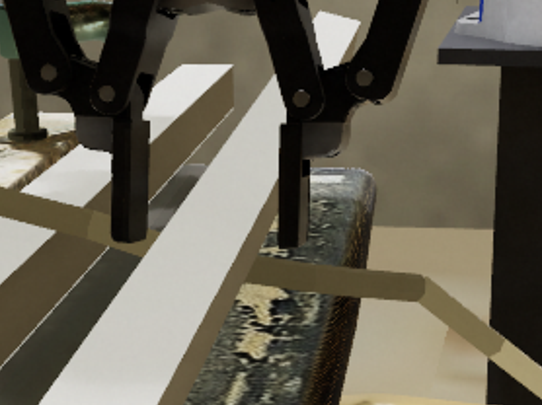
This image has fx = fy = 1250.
The camera's distance to the surface at (135, 41) comes out to 37.2 centimeters.
From where the picture was taken, the surface at (240, 137) is about 45.7 centimeters away.
In this image, the depth of the surface at (537, 347) is roughly 102.8 centimeters.
Looking through the camera, the surface at (201, 291) is about 33.3 centimeters away.
Of the two, the surface at (521, 392) and the surface at (242, 222), the farther is the surface at (521, 392).
The camera sees the surface at (39, 205) at a depth of 42.1 centimeters.
The 3D distance between the surface at (201, 291) and the surface at (135, 41) comes to 8.4 centimeters.
